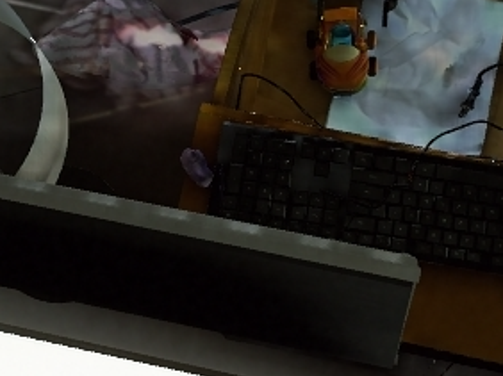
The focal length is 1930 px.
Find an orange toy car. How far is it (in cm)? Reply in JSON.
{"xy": [345, 75], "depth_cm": 269.4}
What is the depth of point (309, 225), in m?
2.26
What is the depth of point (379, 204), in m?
2.26
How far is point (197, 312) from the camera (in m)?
1.99
